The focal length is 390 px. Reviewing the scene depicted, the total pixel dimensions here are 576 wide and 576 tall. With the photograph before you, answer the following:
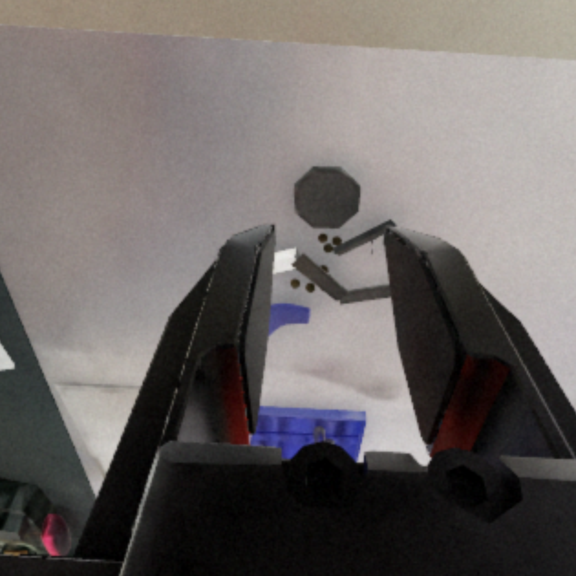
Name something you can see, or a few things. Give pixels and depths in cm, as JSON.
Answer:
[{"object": "dark grey cover", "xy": [326, 194], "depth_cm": 12.0}]

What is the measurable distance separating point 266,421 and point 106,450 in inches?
3.88

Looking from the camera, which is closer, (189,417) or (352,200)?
(189,417)

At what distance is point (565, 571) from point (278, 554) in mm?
16

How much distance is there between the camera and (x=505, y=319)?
7.1 centimetres

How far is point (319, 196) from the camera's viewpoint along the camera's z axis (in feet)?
0.397

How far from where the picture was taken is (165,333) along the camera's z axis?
0.227 feet

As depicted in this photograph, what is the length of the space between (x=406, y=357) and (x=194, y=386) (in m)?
0.049

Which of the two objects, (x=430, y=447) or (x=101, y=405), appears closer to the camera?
(x=430, y=447)

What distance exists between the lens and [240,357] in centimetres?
6.2

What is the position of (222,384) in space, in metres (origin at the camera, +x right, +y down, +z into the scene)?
(-0.011, 0.015, 0.064)

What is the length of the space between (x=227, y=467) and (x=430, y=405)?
52 millimetres

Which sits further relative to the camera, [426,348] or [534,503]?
[426,348]

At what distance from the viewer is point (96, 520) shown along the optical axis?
4.8 centimetres

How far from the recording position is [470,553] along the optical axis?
25 millimetres

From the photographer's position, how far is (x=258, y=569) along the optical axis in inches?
0.97

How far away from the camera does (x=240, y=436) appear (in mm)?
75

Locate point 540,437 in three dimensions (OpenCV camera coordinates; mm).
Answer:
(30, 17, 49)
